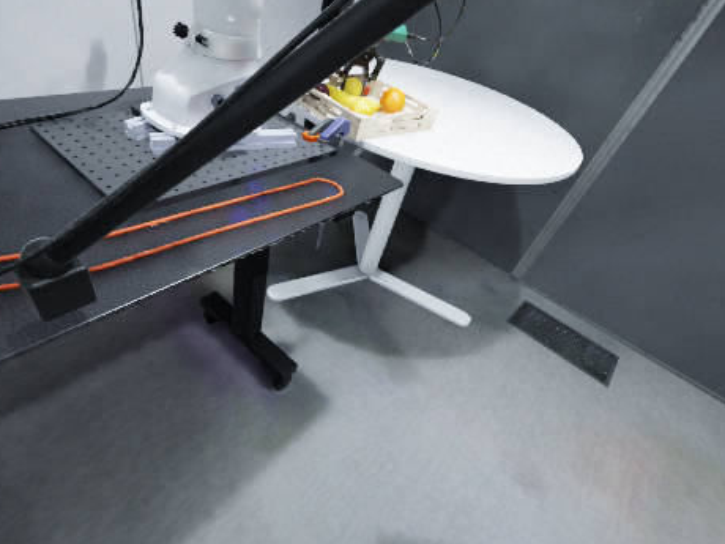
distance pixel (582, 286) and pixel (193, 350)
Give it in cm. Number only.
173
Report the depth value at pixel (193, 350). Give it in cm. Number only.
123
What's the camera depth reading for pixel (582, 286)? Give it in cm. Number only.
192
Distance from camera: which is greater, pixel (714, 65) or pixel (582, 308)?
pixel (582, 308)
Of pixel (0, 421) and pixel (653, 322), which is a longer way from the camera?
pixel (653, 322)
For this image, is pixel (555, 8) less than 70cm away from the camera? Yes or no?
No.
